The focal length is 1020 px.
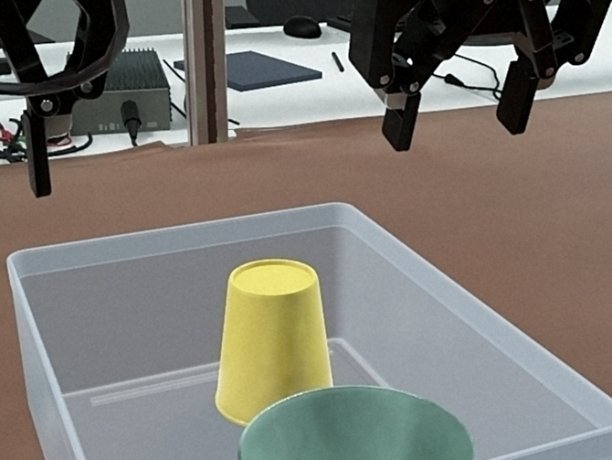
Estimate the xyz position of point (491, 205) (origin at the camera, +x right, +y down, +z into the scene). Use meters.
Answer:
(0.186, -0.025, 1.012)

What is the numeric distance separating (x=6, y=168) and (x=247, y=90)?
0.452 meters

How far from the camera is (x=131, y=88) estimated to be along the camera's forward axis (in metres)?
1.273

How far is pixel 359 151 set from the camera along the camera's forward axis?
118.8 cm

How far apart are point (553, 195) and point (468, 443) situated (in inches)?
21.98

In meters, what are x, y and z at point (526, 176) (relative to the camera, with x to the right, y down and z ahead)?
(0.240, -0.059, 1.097)

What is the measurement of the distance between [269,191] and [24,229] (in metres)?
0.248

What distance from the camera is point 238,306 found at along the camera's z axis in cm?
62.0

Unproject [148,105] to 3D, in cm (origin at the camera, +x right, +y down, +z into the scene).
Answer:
(-19.8, -15.7, 127.9)

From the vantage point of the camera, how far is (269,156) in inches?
46.01

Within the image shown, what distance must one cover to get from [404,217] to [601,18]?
0.472 metres

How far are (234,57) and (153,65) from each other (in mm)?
307

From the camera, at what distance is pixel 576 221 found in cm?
96.7

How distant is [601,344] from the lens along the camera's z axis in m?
0.738

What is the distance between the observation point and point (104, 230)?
0.960 m

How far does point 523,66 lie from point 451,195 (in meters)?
0.499

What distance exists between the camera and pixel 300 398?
22.46 inches

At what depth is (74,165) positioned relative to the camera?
114.5 centimetres
